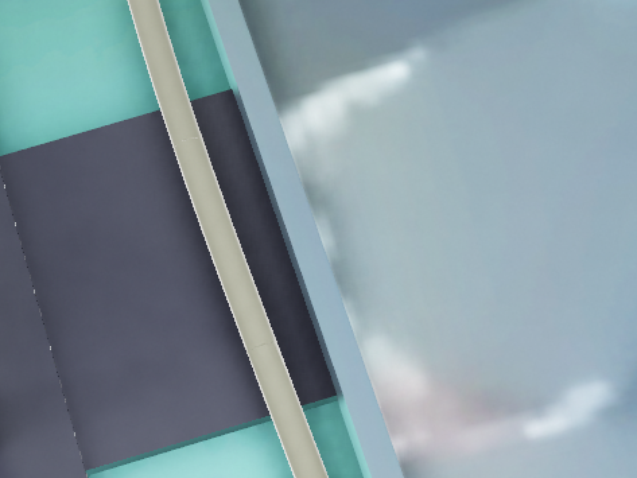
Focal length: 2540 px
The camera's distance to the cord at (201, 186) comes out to 440 mm.
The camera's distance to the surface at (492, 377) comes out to 434 mm.
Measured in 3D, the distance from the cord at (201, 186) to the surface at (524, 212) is 57 mm.
